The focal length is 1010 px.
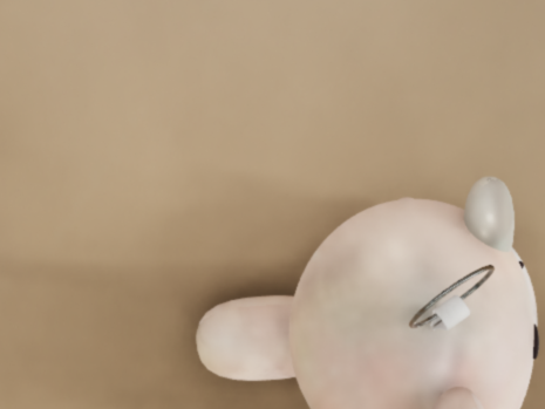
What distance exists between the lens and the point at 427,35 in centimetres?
33.2

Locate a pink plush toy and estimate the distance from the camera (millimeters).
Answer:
(457,338), 257 millimeters

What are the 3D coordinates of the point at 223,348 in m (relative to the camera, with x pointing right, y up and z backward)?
(-0.015, -0.045, -0.318)

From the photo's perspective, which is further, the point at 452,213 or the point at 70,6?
the point at 70,6

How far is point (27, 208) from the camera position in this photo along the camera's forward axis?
0.330m

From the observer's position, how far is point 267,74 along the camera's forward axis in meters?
0.329

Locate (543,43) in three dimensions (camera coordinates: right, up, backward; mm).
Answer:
(88, 53, -336)

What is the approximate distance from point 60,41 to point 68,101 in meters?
0.019

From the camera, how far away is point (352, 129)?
335mm

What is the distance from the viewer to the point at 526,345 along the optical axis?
0.888 feet

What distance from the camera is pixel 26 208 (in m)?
0.330

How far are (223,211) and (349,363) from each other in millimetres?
88

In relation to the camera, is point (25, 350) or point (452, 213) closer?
point (452, 213)

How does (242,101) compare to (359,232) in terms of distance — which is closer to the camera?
(359,232)

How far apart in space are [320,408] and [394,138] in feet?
0.324

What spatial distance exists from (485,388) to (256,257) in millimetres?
102

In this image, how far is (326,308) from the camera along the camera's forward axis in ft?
0.898

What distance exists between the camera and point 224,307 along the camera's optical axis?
0.325 m
